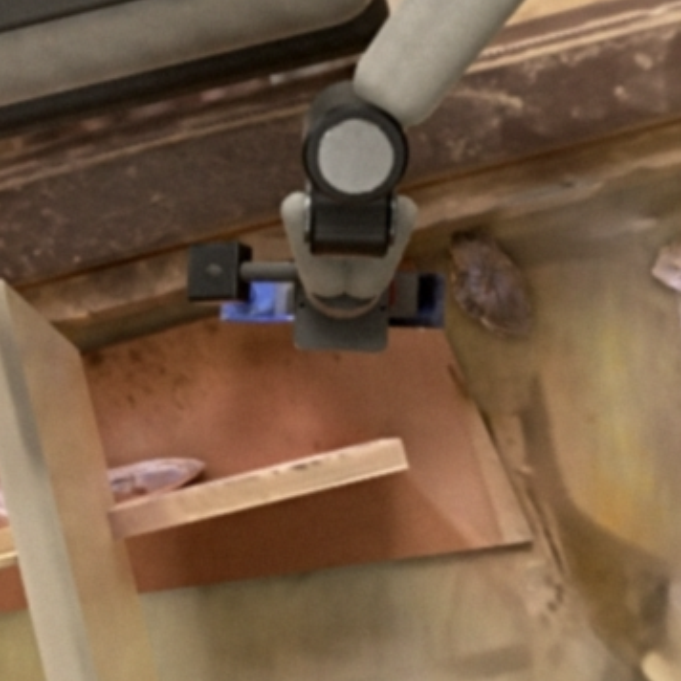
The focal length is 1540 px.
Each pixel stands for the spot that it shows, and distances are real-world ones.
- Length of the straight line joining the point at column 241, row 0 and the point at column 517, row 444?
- 0.44 m.
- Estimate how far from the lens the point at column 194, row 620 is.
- 1.29 m.
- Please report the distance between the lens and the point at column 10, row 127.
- 1.23 m.
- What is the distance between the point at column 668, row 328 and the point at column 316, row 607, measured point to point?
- 0.38 m.
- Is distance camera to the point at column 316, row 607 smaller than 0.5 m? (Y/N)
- N.
